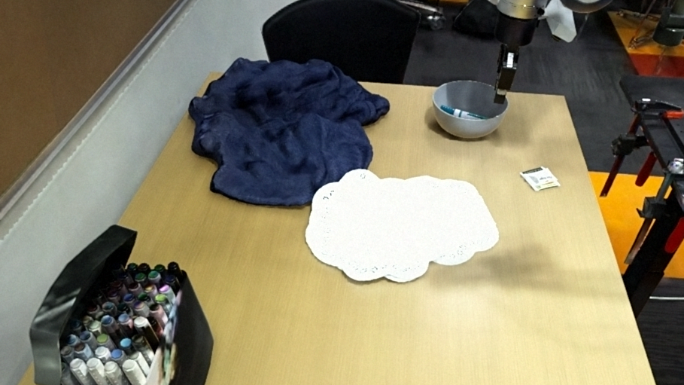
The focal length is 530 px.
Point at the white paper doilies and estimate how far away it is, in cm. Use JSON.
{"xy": [427, 194], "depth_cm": 105.7}
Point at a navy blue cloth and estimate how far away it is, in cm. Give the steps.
Pixel: (312, 122)
Edges: (194, 130), (365, 134)
Span in pixels = √((365 − 194)² + (134 − 130)²) = 171 px
Real span ≈ 36.0 cm
Distance from the camera = focal length × real span ÷ span in pixels = 530 × 36.0 ÷ 171 = 111.6 cm
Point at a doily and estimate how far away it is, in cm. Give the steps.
Pixel: (413, 220)
Edges: (310, 219), (446, 246)
Span in pixels = √((446 − 310)² + (246 − 219)²) = 139 px
Real span ≈ 25.2 cm
Distance from the camera = focal length × real span ÷ span in pixels = 530 × 25.2 ÷ 139 = 96.1 cm
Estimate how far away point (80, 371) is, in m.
0.57
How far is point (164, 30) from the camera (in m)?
1.18
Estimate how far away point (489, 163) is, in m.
1.14
